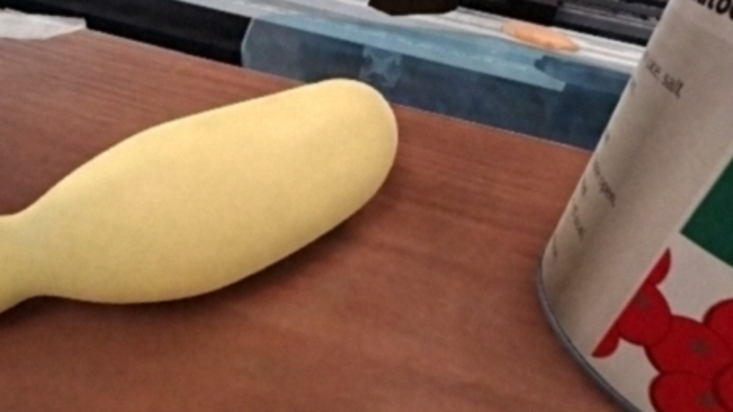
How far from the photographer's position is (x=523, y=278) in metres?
0.110

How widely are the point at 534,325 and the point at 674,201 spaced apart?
0.123ft

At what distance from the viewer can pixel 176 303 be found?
89 mm

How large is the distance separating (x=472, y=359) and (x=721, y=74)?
0.057 metres

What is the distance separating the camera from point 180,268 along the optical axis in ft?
0.244

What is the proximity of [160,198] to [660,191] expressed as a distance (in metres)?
0.072

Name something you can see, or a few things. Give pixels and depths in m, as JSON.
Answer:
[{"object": "banana", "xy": [158, 201], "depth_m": 0.071}]

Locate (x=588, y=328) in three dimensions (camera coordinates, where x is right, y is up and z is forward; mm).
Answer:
(38, -21, 90)

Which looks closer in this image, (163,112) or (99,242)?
(99,242)

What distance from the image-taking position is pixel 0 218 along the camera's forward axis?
76 mm

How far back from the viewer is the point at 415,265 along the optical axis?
10.7 cm

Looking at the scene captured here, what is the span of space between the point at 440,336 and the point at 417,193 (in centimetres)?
4.4

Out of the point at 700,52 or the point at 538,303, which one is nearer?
the point at 700,52

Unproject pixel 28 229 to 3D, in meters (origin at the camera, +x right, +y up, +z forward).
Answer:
(-0.049, -0.003, 0.072)

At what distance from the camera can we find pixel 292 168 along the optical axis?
0.266 ft

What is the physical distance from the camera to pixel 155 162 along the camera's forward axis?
0.237 ft

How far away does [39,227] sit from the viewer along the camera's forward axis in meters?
0.071
